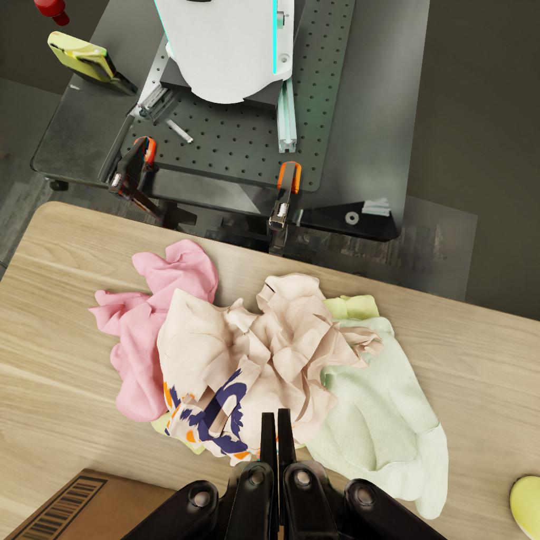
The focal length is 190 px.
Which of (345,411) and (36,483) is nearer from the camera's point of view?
(345,411)

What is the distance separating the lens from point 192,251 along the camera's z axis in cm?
28.9

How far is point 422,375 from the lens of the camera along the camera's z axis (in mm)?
287

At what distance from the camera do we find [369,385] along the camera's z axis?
24.6 centimetres

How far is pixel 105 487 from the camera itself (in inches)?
9.84

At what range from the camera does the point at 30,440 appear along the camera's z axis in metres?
0.276

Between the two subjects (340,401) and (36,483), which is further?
(36,483)

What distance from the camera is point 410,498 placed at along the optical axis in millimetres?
199

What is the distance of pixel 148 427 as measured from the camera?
278 mm

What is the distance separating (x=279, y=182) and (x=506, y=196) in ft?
5.248

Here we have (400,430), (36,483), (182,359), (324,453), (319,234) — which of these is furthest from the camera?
(319,234)

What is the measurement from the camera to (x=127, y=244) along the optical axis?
0.324m

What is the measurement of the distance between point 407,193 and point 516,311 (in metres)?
0.826

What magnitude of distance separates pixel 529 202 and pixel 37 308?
2064mm

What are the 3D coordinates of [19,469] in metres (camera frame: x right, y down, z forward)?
(-0.362, 0.288, 0.270)

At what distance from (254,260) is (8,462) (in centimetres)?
46.4

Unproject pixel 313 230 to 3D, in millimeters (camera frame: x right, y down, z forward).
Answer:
(244, -223, 1045)
